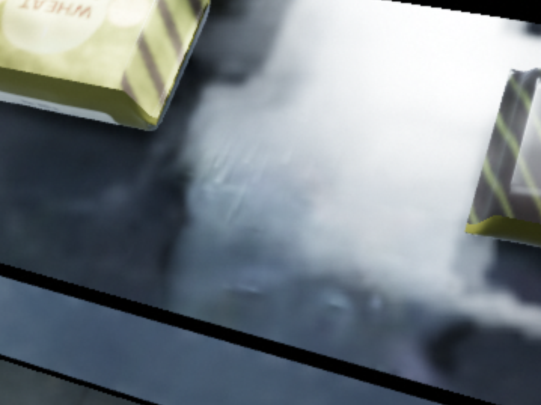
Measured from the camera, point (397, 404) sits behind point (44, 66) by 11.5 inches.
Point (428, 237) appears at a camera distance of 23.6 inches.
distance from point (293, 381) to point (397, 404) is roughly 3.8 inches
The distance from the camera to point (161, 91) is 25.6 inches.
